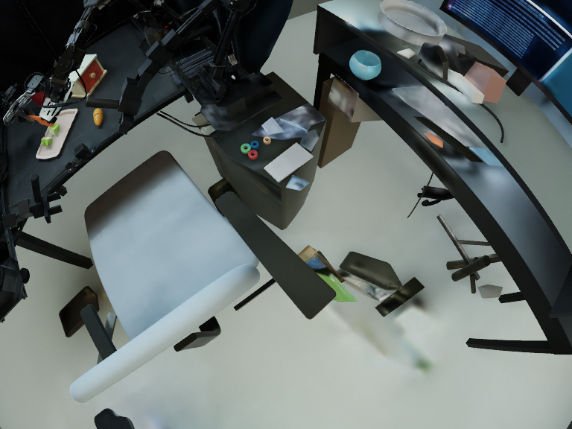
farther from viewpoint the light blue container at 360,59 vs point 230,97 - The light blue container at 360,59.
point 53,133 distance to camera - 31 in.
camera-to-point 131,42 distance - 38 in.
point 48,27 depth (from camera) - 30 in.
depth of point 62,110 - 33 in.
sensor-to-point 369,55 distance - 33 in.
